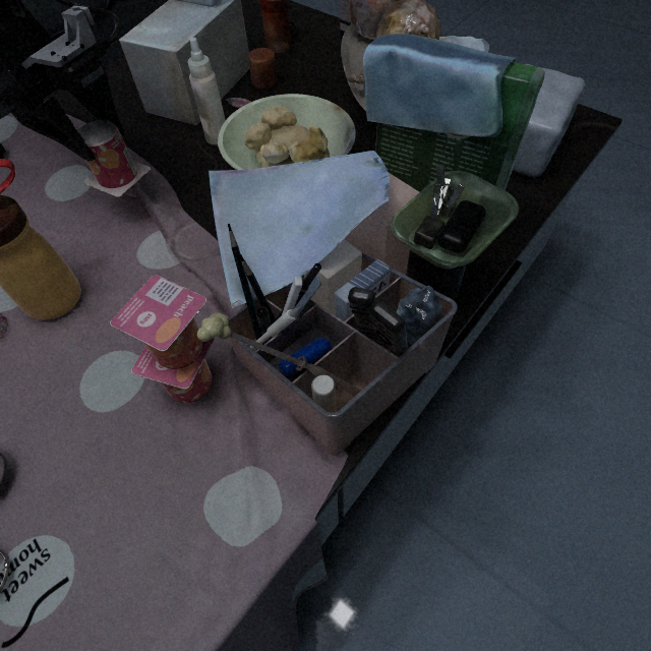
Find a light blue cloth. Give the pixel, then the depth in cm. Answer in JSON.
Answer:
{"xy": [473, 106], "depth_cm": 48.0}

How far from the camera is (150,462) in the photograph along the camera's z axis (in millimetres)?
489

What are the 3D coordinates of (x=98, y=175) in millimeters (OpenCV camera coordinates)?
(-278, -183, 603)

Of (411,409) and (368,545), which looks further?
(368,545)

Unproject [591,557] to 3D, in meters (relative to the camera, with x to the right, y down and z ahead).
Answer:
(0.443, 0.387, 0.822)

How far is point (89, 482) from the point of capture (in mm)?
480

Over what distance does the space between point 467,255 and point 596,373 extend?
697mm

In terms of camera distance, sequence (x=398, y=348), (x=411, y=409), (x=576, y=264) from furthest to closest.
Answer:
(x=576, y=264) > (x=411, y=409) > (x=398, y=348)

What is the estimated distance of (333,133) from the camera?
2.354 feet

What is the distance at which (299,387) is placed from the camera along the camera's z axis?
0.445m

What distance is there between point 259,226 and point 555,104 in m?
0.433

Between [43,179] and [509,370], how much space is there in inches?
35.42

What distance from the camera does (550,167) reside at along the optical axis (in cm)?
71.2

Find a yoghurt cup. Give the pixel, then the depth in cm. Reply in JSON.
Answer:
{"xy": [122, 175], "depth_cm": 60.7}

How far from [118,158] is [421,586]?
776 mm

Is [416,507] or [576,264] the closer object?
[416,507]

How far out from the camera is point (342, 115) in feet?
2.293

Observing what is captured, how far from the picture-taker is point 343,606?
0.793m

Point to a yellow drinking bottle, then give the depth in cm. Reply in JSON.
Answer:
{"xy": [34, 276], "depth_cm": 53.0}

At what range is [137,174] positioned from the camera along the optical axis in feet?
2.060
